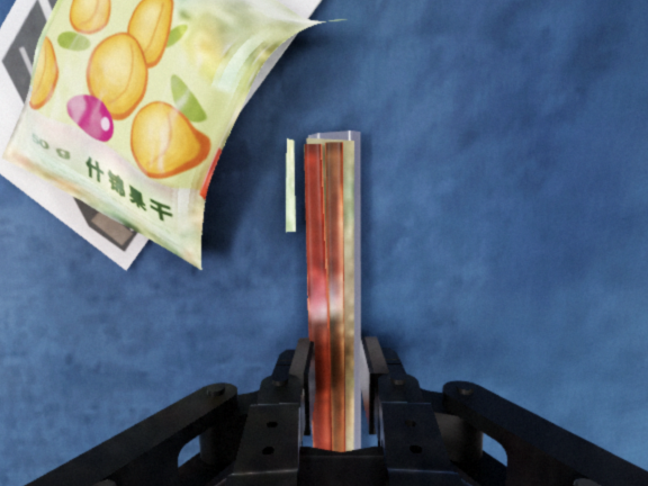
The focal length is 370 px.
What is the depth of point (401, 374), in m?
0.12
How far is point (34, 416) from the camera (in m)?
0.18
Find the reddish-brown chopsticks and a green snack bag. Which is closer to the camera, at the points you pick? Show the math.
Reddish-brown chopsticks: pixel (342, 261), depth: about 14.4 cm
Green snack bag: pixel (149, 120), depth: about 12.1 cm
Depths: 12.1 < 14.4
Closer: green snack bag
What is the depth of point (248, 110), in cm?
14.9
